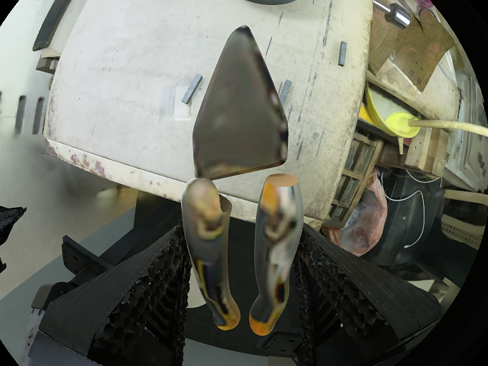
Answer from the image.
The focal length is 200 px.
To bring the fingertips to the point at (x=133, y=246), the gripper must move 26 cm left, 26 cm down and 21 cm forward.
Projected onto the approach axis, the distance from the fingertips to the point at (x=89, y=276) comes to 7 cm.
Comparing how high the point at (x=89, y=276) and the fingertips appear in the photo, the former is lower.
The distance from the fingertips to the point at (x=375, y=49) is 31 cm.
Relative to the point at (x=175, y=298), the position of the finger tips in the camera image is higher.
